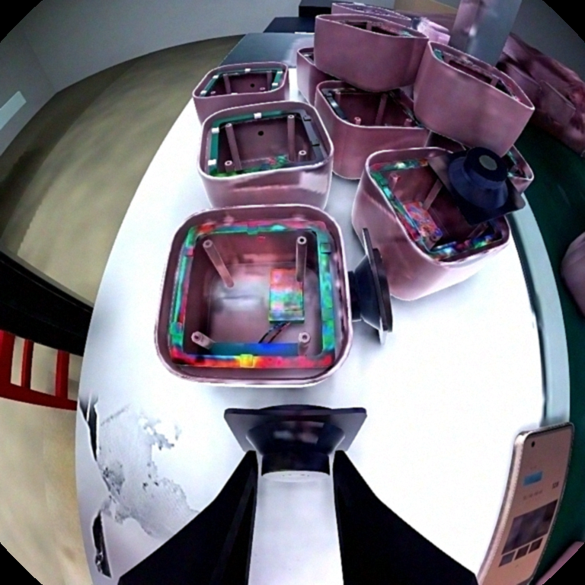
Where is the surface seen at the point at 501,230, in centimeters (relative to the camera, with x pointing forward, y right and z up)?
(12.9, 13.3, 3.9)

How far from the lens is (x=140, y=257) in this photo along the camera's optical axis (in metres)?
0.180

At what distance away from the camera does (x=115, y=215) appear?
1128mm

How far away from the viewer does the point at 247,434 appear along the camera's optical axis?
0.098 meters

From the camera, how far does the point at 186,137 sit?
23.3 centimetres

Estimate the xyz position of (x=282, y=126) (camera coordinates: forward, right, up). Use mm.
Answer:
(186, -8, 134)

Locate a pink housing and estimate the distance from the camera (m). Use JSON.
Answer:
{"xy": [230, 303], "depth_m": 0.164}

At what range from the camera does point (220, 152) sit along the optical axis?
193mm

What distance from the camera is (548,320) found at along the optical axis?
15.9 centimetres

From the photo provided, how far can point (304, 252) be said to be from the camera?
0.419 feet

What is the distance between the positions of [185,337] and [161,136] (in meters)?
1.783

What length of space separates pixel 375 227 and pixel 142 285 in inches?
6.40

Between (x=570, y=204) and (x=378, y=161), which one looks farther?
(x=570, y=204)

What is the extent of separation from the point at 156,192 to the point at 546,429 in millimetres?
380

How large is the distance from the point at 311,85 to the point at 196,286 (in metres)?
0.235

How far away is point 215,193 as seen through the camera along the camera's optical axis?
0.144 metres

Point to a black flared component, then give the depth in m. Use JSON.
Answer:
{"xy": [276, 429], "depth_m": 0.089}

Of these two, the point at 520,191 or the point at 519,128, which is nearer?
the point at 519,128

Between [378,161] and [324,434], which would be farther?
[378,161]

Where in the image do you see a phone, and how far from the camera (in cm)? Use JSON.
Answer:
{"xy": [538, 456], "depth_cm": 10.8}
